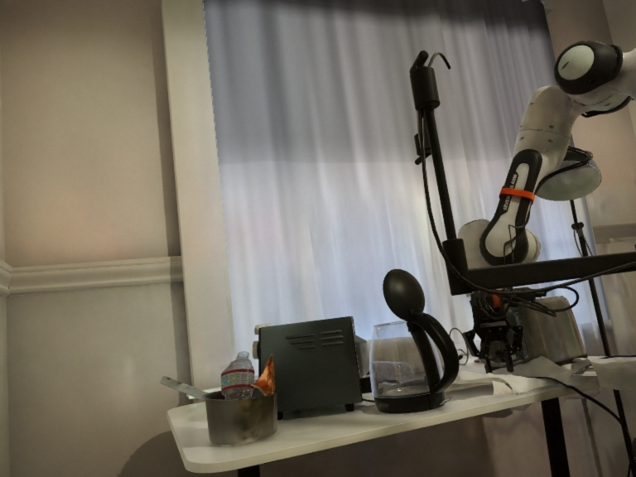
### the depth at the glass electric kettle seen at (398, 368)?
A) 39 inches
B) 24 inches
A

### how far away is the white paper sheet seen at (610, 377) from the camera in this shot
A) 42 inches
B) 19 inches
A

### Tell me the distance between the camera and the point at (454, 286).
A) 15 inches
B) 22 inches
B

